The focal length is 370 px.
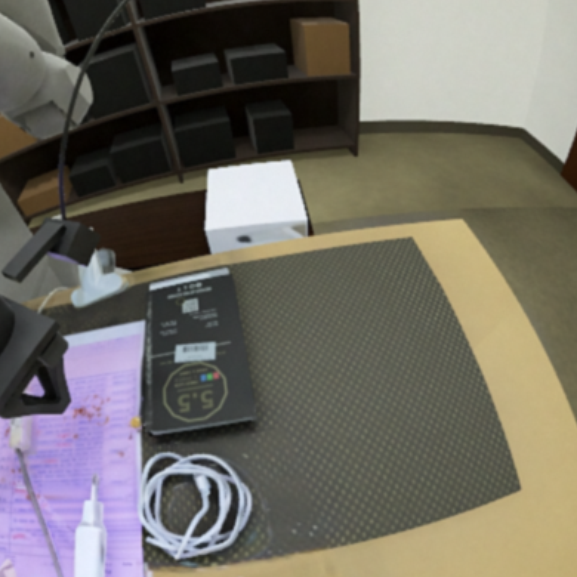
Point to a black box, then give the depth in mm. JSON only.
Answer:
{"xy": [203, 392], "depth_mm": 295}

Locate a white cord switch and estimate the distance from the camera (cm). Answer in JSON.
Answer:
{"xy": [21, 432], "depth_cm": 26.5}

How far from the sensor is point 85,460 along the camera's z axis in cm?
26.5

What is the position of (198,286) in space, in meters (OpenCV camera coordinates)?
(-0.091, -0.003, 0.374)

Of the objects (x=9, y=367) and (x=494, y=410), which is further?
(x=494, y=410)

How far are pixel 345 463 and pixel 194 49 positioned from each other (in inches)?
80.61

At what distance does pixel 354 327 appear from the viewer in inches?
14.16

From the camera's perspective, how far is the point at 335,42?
1577mm

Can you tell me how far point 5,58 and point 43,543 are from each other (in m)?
0.457

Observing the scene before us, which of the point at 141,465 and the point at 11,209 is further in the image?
the point at 11,209

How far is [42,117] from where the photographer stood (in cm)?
40.0

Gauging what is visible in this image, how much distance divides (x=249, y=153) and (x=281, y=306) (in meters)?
1.798

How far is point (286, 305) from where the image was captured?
0.379 metres

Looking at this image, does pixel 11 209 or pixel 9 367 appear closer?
pixel 9 367

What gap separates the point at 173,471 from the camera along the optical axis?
0.833 feet

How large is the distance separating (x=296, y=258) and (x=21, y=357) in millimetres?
311

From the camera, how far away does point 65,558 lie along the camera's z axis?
20.5 centimetres

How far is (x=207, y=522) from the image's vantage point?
0.240 meters

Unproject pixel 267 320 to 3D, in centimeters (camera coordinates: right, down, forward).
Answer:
(-2.1, 3.1, 36.7)
